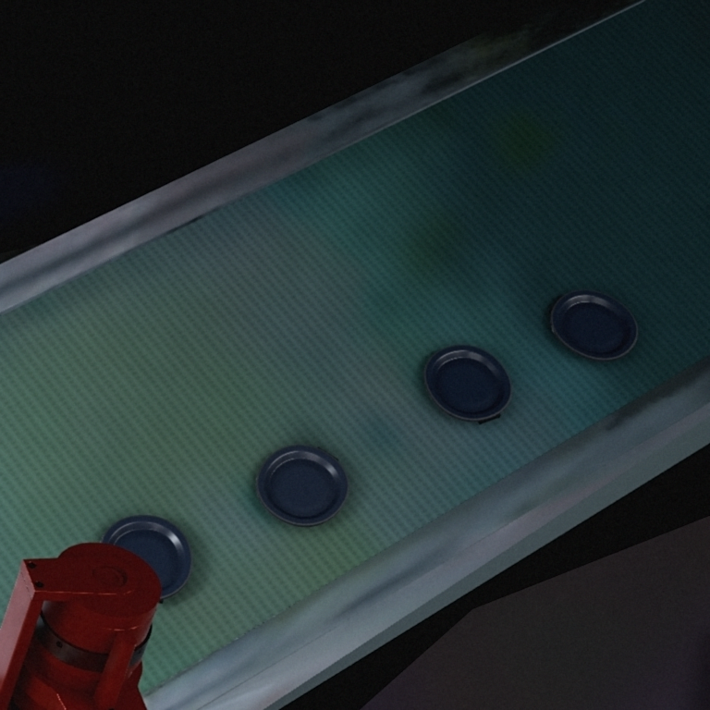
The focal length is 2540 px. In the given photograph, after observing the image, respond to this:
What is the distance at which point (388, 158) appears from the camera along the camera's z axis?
200.8 centimetres

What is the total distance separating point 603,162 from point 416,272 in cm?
20.5

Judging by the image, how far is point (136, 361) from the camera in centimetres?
184.9

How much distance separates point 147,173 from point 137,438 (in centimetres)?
35.2

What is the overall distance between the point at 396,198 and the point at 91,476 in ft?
1.186

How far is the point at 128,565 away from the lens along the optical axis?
4.694 feet

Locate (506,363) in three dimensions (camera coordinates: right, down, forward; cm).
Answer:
(11.4, 0.7, 190.5)

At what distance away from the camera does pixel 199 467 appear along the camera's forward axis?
5.921 ft

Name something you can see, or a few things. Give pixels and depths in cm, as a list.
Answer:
- dark round disc (448,379): 188.1 cm

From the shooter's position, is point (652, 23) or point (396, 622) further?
point (652, 23)

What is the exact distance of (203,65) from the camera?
6.659ft

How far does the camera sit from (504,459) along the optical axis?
1853mm

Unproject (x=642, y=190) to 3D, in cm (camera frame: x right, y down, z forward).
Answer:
(23.1, -13.2, 203.2)

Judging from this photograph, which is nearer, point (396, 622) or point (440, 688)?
point (396, 622)

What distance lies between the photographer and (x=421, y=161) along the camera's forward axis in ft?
6.602

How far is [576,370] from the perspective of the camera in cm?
191.2

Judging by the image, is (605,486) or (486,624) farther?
(486,624)

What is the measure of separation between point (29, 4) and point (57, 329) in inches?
9.37
